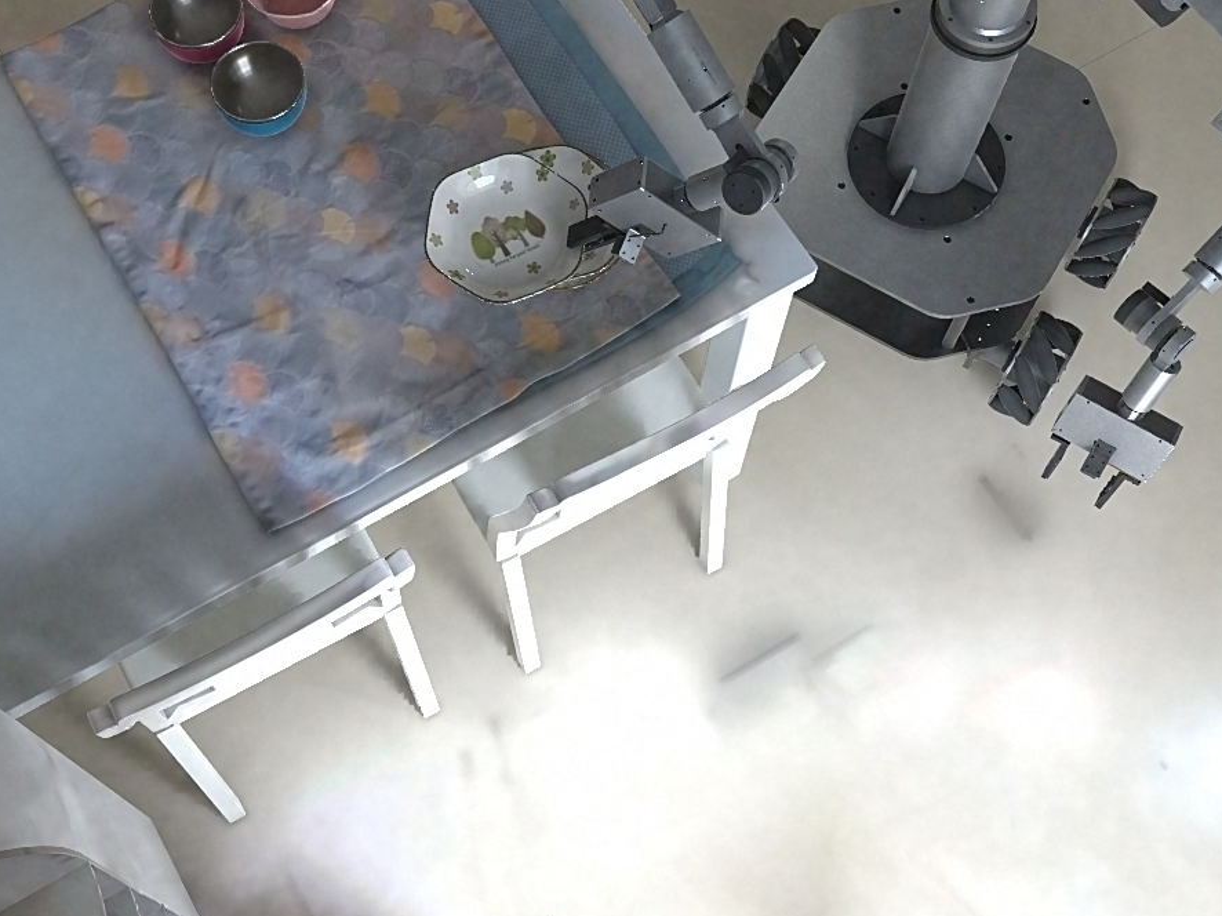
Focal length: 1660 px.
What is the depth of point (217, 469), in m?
2.021
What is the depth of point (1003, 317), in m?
2.738
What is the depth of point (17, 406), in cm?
205.6
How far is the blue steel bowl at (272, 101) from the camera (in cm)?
215.6
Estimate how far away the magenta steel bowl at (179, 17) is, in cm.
224.3
